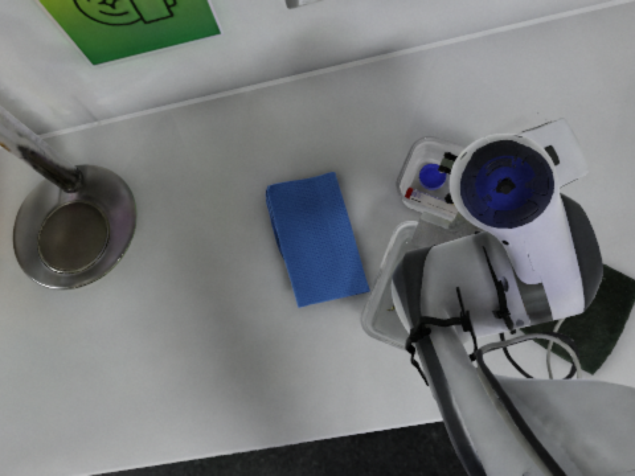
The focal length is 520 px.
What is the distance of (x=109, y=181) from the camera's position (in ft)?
2.817

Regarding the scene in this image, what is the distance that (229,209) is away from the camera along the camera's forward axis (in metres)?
0.827

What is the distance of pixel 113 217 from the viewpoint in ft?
2.756

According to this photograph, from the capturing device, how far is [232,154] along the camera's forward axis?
856 millimetres

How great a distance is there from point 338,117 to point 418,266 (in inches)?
16.96

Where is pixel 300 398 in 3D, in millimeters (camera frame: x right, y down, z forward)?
(-24, 226, 732)

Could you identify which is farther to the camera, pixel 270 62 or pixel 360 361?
pixel 270 62

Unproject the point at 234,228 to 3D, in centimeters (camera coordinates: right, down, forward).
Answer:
(-13.1, -1.6, 81.7)

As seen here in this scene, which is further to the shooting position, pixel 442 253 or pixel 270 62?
pixel 270 62

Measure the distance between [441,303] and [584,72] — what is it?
57.1 centimetres

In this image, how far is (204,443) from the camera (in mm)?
726

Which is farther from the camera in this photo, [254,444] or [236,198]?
[236,198]

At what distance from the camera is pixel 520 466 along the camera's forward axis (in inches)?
11.76

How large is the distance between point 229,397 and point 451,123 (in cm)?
53.7

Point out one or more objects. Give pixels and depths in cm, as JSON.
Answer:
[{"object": "blue cloth", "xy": [316, 246], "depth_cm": 77.4}]

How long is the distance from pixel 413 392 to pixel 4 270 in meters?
0.681

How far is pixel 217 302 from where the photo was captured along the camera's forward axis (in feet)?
2.573

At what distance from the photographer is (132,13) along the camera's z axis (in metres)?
0.683
